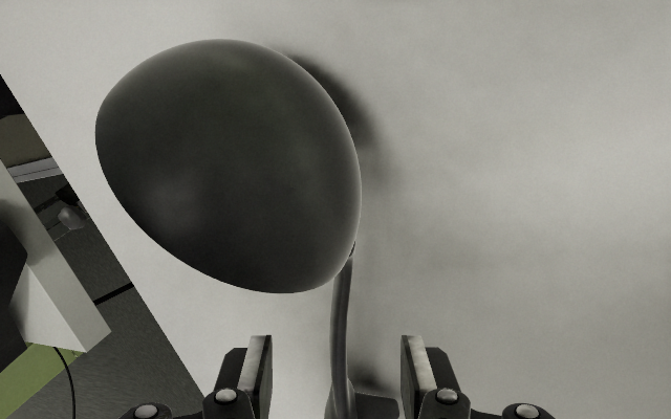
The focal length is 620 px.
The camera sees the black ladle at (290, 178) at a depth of 0.16 m.
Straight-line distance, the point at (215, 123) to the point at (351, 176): 0.05 m.
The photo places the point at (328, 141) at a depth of 0.17 m.
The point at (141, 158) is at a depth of 0.16 m.
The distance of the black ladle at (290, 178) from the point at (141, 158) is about 0.04 m.
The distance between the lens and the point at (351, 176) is 0.18 m.
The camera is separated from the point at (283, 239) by 0.16 m.
